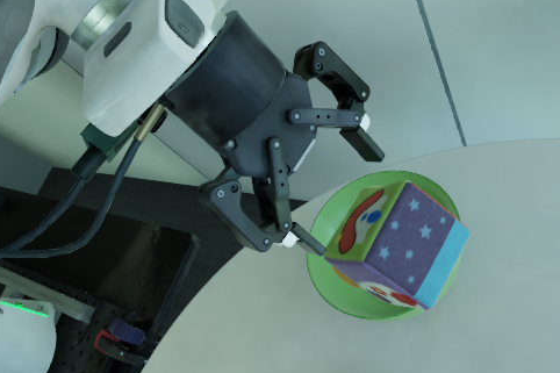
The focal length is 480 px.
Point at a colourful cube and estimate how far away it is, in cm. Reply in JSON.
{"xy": [372, 243], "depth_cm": 36.7}
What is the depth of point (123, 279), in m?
0.810
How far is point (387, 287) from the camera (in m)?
0.385
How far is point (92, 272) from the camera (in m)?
0.853
